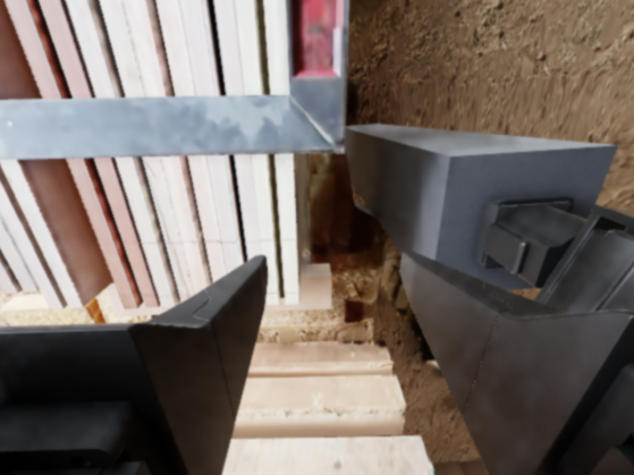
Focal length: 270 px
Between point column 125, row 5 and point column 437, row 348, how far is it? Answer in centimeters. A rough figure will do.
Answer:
27
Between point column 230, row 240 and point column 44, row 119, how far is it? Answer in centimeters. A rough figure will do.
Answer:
16
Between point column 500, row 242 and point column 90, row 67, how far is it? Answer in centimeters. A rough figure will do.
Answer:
34
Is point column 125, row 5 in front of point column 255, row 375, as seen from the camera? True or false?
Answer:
true
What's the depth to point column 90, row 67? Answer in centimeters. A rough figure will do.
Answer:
19
